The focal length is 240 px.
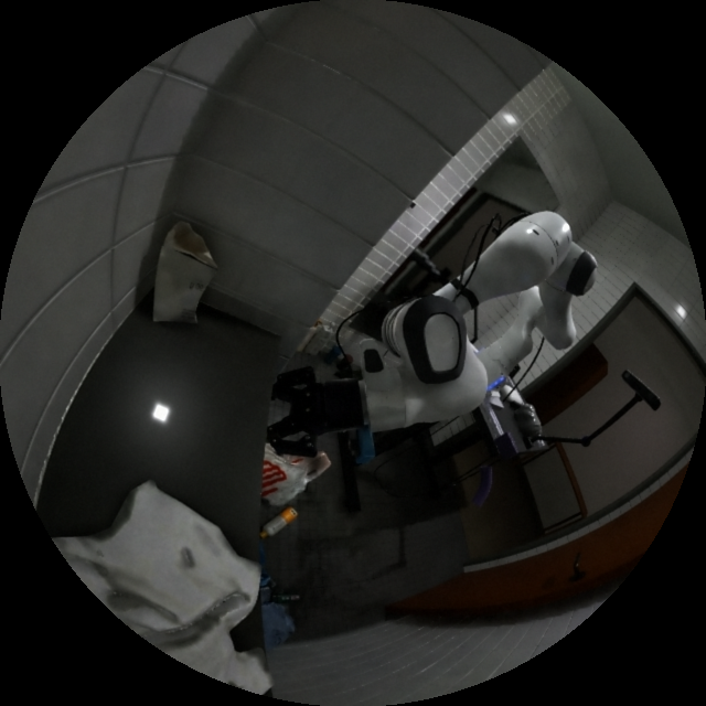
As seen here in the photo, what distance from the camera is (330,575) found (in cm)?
81.6

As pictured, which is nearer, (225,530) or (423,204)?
(225,530)

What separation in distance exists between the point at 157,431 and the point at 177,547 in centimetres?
10.6

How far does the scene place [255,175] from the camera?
7.70 inches

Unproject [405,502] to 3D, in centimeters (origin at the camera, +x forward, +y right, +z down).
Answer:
(138.0, 34.6, 98.7)

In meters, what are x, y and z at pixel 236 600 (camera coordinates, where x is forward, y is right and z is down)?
(0.100, -0.088, 0.187)

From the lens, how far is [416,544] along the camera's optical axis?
3.871 feet

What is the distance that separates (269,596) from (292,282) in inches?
44.87

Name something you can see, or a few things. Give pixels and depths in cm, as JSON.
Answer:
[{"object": "small paper bag", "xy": [182, 258], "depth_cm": 20.2}]

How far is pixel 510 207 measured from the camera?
1.13m

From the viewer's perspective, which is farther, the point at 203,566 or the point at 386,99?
the point at 386,99

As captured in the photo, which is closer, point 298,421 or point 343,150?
point 343,150

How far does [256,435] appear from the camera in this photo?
23.4 centimetres

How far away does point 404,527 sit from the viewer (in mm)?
1231

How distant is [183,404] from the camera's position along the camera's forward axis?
0.20m

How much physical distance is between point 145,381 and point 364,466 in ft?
4.69

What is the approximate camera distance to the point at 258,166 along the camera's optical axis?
18.8 cm

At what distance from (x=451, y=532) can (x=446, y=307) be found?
1898 millimetres
